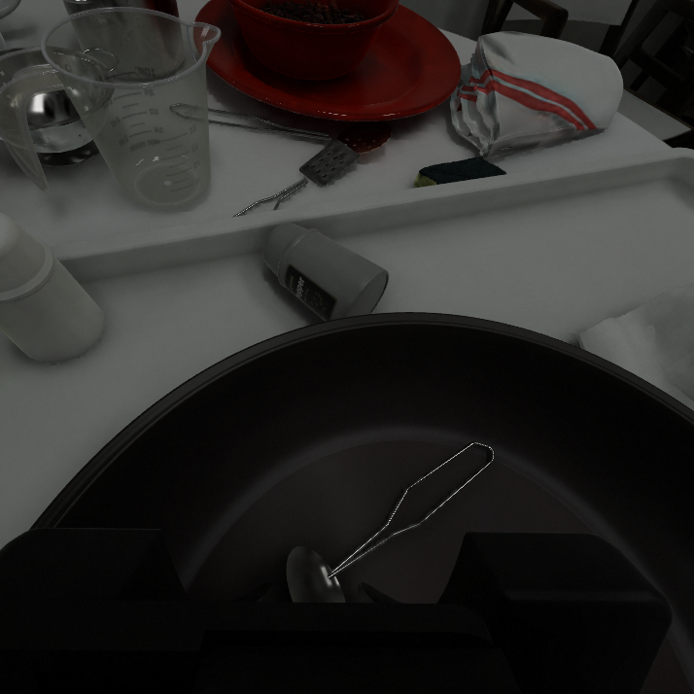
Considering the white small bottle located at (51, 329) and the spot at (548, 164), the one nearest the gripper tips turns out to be the white small bottle located at (51, 329).
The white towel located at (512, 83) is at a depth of 12.5 inches.
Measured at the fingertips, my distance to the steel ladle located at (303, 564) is 0.6 inches.
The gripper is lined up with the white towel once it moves 6.6 inches to the right and 10.2 inches up.
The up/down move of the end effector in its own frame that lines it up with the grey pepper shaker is 4.4 inches up.
